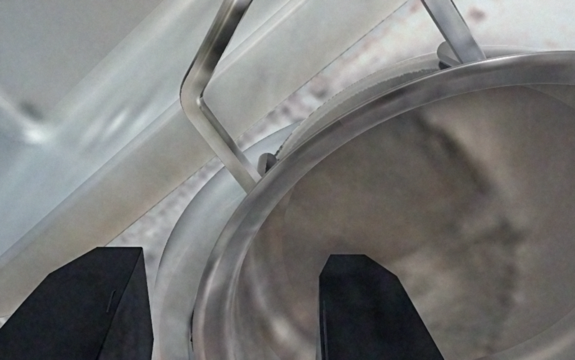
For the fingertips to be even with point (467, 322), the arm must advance twenty millimetres.
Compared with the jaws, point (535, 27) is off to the right.
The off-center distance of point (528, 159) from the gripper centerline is fifty-six millimetres to the right.
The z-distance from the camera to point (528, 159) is one hundred seven millimetres.
